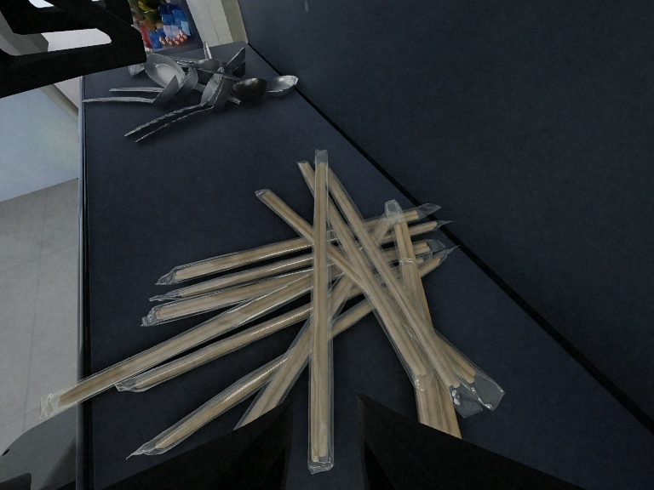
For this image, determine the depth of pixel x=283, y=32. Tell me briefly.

The range from the camera to pixel x=283, y=32 is 306 mm.

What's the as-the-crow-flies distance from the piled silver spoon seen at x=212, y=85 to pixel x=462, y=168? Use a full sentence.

The piled silver spoon seen at x=212, y=85 and pixel x=462, y=168 are 370 mm apart.

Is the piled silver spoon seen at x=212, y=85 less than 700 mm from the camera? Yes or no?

Yes.

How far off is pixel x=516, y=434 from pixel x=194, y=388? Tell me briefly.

The straight-line distance between pixel x=194, y=388 and pixel x=516, y=434 is 207 mm.

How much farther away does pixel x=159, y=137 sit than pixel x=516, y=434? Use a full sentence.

The offset in depth of pixel x=159, y=137 relative to pixel x=516, y=434 is 146 mm.

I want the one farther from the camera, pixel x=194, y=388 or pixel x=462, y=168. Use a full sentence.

Of pixel x=194, y=388 and pixel x=462, y=168, the one with the larger depth is pixel x=462, y=168.

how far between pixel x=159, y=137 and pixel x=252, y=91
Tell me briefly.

As the crow flies, pixel x=159, y=137 to pixel x=252, y=91 is 140 mm.

